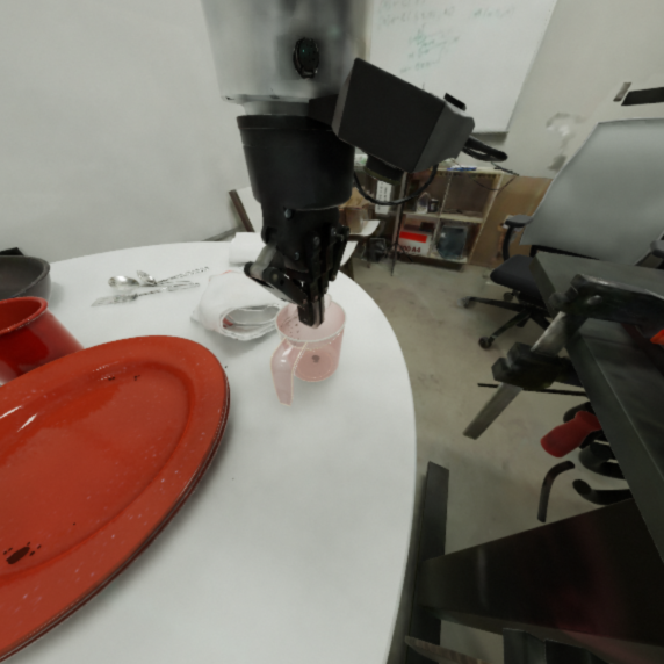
Operator: How far does the surface at (543, 324) lie from the point of view of this shot? Measure in metres. Round it. Reply in plain English.
Robot: Measured from the camera, the surface at (543, 324) is 1.27 m away.
Operator: Is it more than 0.3 m from the camera to the surface at (107, 605)? True or false?
Robot: False
Operator: how far away is the surface at (261, 113) from the camera in this shot
Measure in metres. Round it. Reply in plain English.
Robot: The camera is separated from the surface at (261, 113) by 0.12 m.
Operator: Work out how far the surface at (225, 213) is from the surface at (543, 324). Measure in metres. Round it. Reply in plain English.
Robot: The actual distance between the surface at (225, 213) and the surface at (543, 324) is close to 1.91 m.
Operator: Depth to the surface at (534, 586), please. Measure in metres. Round it. Reply in plain English.
Robot: The surface at (534, 586) has a depth from the camera of 0.26 m.
Operator: Say the depth of the surface at (225, 287). Measure in metres. Round it. Reply in plain English.
Robot: The distance between the camera and the surface at (225, 287) comes out to 0.35 m.
